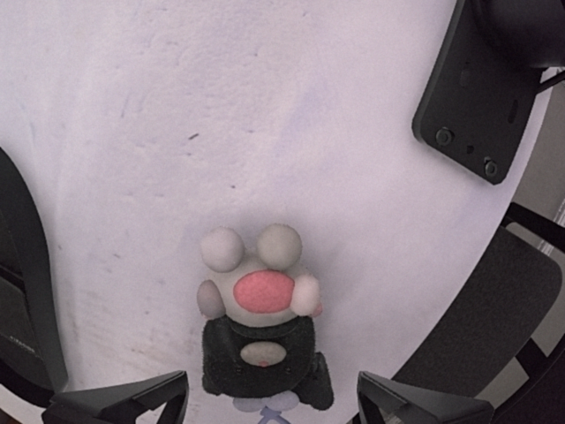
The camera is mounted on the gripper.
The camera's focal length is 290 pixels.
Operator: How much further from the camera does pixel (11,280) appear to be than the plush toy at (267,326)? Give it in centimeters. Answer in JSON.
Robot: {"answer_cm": 2.7}
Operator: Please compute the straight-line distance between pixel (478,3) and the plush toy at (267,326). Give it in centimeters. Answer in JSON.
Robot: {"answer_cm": 19.1}
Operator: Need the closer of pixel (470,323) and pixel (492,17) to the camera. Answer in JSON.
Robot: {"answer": "pixel (492,17)"}
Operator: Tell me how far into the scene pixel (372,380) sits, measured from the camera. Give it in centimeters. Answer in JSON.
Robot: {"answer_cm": 11.2}
